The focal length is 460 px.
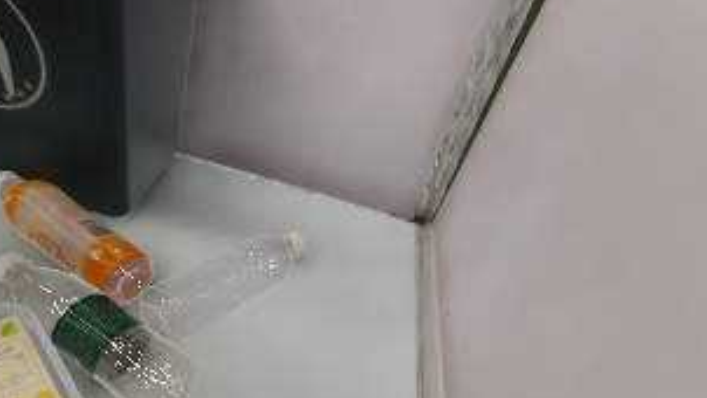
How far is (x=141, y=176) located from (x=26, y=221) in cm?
15.4

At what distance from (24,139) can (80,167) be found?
0.062m

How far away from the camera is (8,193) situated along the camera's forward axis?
0.501 m

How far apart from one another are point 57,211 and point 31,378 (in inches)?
8.55

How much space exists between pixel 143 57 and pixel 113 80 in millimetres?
56

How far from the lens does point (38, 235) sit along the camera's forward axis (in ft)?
1.574

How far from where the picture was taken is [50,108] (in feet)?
1.637

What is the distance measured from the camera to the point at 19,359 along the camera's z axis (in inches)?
13.00

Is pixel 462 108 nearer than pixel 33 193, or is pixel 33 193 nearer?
pixel 33 193

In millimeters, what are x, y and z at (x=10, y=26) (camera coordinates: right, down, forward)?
(-320, -150, 450)

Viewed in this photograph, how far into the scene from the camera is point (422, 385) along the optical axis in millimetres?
542

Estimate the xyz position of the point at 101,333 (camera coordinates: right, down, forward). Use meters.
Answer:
(-0.225, 0.124, 0.388)

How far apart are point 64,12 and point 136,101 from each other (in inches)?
4.49

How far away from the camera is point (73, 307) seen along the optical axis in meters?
0.400

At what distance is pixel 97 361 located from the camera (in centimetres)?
37.9

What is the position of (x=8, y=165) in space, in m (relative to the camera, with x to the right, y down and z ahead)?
(-0.415, -0.031, 0.552)

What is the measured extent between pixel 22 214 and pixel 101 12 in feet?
0.748

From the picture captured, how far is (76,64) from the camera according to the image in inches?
18.37

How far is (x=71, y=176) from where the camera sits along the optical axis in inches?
21.77
